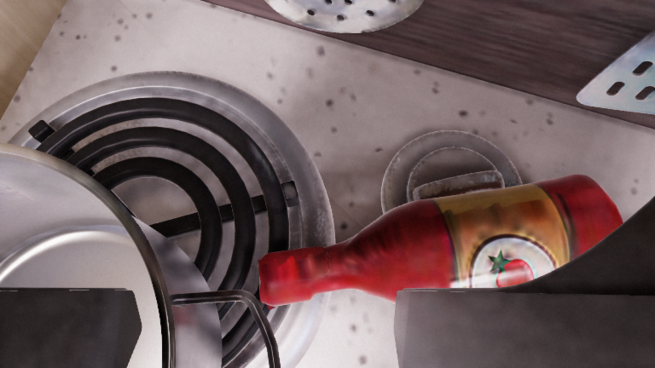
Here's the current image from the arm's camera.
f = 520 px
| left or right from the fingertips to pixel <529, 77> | right |
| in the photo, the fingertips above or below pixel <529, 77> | below |
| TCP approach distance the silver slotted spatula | 7.9 cm |
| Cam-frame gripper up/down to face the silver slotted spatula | up |
